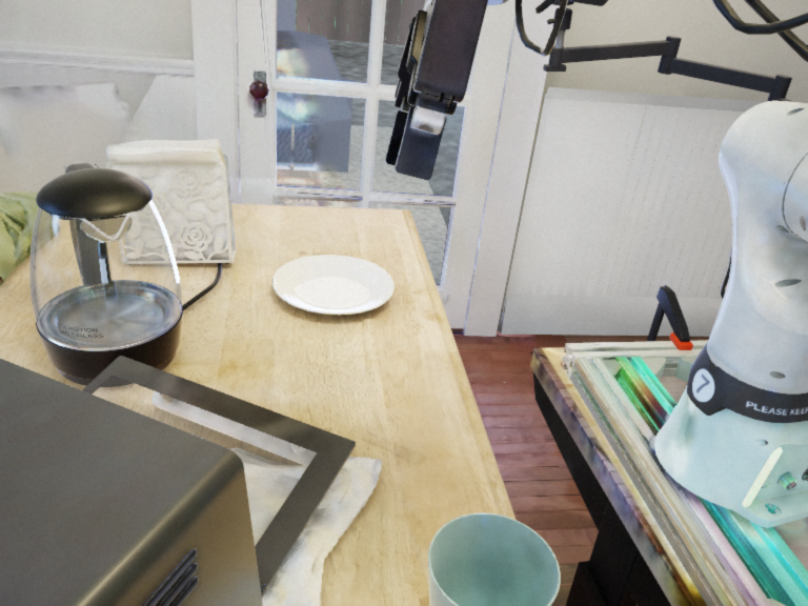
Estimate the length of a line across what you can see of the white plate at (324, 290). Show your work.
Real size ≈ 17.2 cm
Edges: (272, 284), (394, 284)
Size in the image = 394 - 272 = 122 px
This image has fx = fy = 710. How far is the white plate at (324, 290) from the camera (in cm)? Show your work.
Depth = focal length × real size / size in the image = 710 × 17.2 / 122 = 100.1 cm
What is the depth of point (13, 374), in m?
0.478
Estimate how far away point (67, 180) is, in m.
0.725
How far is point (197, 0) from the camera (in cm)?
197.6
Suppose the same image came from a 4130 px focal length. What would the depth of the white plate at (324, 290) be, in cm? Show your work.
Depth = focal length × real size / size in the image = 4130 × 17.2 / 122 = 582.3 cm
